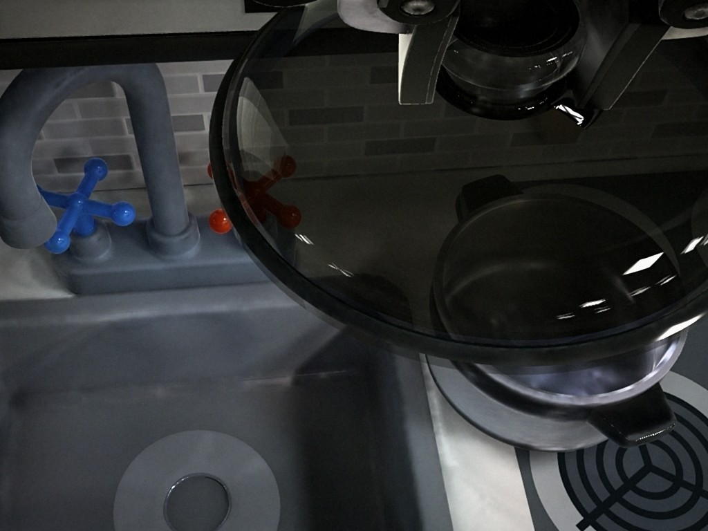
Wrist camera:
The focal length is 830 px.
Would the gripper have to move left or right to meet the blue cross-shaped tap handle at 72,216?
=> left
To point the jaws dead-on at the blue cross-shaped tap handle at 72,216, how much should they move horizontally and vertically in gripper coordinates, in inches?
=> 6.6 inches to the left, 1.2 inches up
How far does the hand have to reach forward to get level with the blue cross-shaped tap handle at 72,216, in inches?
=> approx. 9.7 inches
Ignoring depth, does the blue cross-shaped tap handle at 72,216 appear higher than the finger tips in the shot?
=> no
